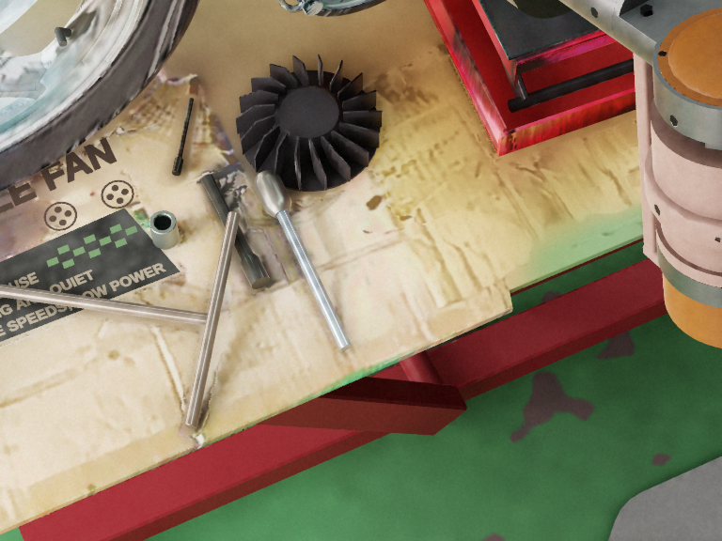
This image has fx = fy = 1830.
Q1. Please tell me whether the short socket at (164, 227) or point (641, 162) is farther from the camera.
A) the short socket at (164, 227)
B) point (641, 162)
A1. A

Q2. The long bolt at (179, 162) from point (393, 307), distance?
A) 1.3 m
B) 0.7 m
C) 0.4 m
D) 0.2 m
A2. D

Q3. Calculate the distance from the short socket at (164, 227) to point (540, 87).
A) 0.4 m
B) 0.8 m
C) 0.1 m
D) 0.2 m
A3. A

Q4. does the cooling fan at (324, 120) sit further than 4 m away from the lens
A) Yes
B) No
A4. B

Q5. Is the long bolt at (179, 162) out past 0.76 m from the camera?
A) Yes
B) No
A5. A

